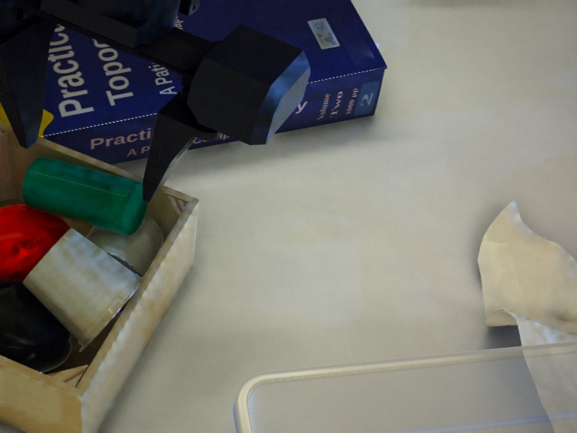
(1) Estimate depth: the green cylinder at [86, 204].
Solution: 0.56 m
(2) depth from camera for the coffee pod at [86, 275]
Solution: 0.53 m
(3) Does the surface at [153, 114] lie beyond 0.3 m of the camera? Answer yes or no.
Solution: yes
(4) What's the depth to the surface at [270, 325]?
Solution: 0.61 m
(5) What's the depth of the surface at [558, 297] in this frame?
Solution: 0.63 m
